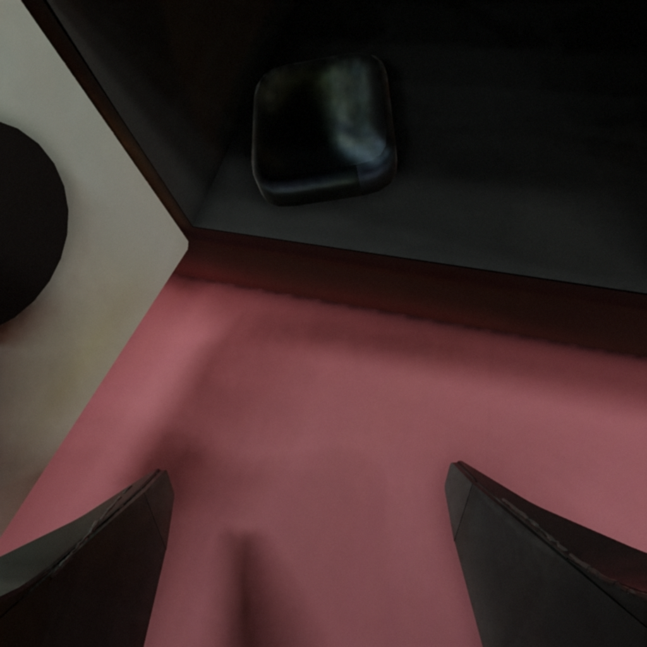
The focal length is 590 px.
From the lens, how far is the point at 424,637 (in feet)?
0.52

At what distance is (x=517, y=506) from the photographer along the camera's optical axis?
108 millimetres

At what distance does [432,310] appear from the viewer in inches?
7.50

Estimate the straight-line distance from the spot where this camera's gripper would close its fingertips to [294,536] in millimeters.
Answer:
45

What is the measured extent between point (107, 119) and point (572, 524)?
0.14 metres

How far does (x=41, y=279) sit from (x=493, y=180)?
0.12 m

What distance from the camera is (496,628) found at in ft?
0.38

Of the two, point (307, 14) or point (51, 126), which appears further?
point (307, 14)

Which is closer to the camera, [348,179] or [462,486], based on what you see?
[462,486]

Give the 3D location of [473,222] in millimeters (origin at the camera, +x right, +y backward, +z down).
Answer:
(43, -168, -29)

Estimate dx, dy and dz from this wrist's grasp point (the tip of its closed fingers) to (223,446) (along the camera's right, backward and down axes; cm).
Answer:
(-2.9, -4.9, 0.7)

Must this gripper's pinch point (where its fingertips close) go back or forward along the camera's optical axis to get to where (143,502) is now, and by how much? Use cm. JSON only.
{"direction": "back", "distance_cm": 1.9}

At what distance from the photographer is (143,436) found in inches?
7.82

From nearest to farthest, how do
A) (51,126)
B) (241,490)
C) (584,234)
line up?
1. (51,126)
2. (584,234)
3. (241,490)

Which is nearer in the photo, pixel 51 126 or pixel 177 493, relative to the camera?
pixel 51 126

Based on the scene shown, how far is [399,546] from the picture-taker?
0.554ft

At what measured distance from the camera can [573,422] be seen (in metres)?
0.18

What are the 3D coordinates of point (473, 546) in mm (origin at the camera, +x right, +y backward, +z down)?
(32, -127, 48)

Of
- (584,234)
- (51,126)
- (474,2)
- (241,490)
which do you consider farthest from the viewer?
(474,2)

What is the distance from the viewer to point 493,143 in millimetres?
180

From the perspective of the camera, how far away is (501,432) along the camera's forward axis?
178 mm

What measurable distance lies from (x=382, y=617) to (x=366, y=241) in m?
0.10

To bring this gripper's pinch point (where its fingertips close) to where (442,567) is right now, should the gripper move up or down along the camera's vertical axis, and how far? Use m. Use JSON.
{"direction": "down", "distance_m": 0.035}

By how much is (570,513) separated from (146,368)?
0.14 meters

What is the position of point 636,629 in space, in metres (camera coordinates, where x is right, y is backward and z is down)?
(0.036, -0.068, 0.035)

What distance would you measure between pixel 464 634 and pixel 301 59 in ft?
0.63

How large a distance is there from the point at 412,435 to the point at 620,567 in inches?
4.10
